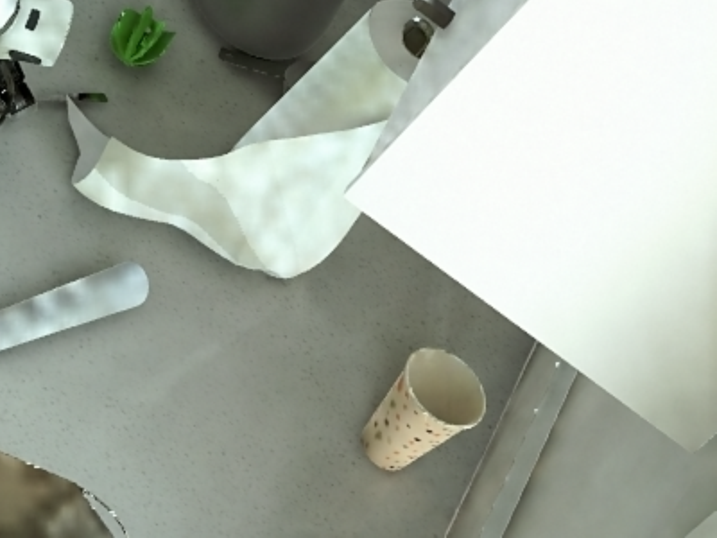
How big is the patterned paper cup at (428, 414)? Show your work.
Physical size ~ 12.6 cm
Opposite edges: (393, 469), (462, 361)
Apparent size = sqrt((462 - 393)**2 + (469 - 361)**2) = 128 px
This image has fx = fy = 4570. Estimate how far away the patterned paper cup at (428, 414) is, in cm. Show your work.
Depth = focal length * physical size / apparent size = 4570 * 12.6 / 128 = 449.9 cm
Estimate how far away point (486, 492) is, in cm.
439.3
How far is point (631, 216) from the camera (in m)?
3.779
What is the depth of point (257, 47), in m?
4.671
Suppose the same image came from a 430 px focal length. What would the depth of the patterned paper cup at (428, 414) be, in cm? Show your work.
Depth = focal length * physical size / apparent size = 430 * 12.6 / 128 = 42.3 cm
